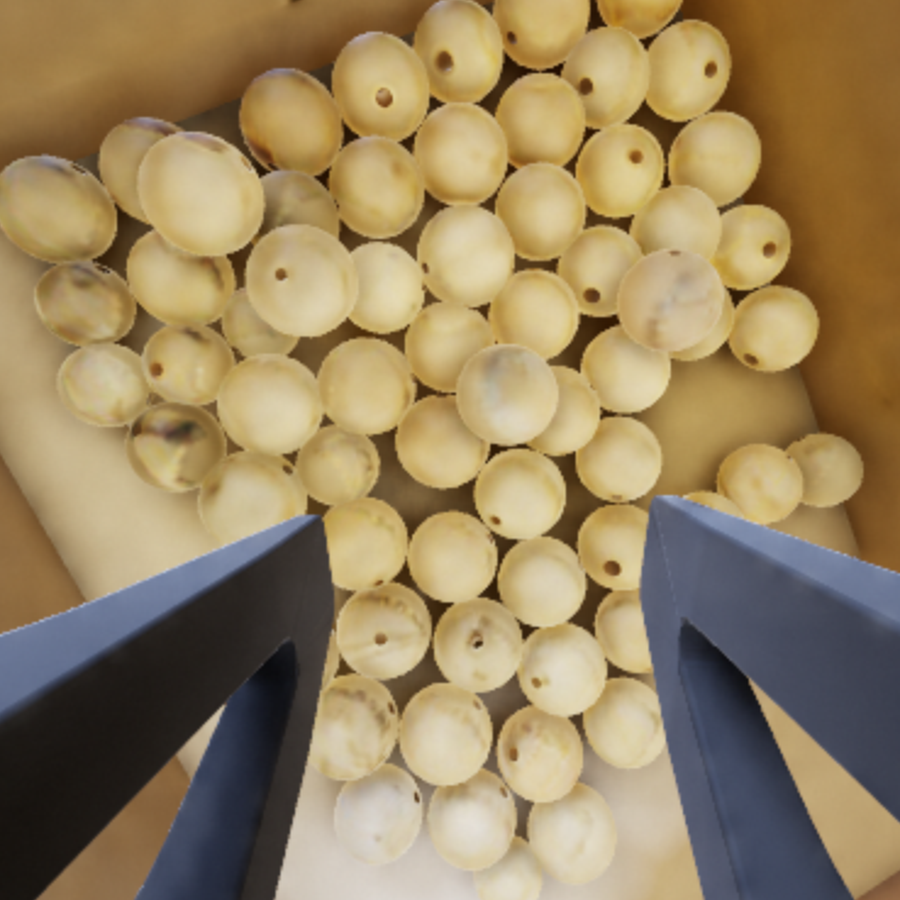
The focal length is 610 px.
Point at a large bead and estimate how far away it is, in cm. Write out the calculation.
Position in the image: (489, 669)
Edge pixels: (434, 645), (521, 645)
Size in the image = 521 − 434 = 87 px
Physical size ≈ 2.7 cm
Depth = focal length × physical size / size in the image = 610 × 2.7 / 87 = 18.9 cm
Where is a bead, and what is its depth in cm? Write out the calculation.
Position in the image: (289, 279)
Edge pixels: (246, 280), (358, 280)
Size in the image = 358 − 246 = 112 px
Physical size ≈ 2.8 cm
Depth = focal length × physical size / size in the image = 610 × 2.8 / 112 = 15.2 cm
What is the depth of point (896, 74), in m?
0.153
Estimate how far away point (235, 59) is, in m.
0.172
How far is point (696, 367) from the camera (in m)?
0.224
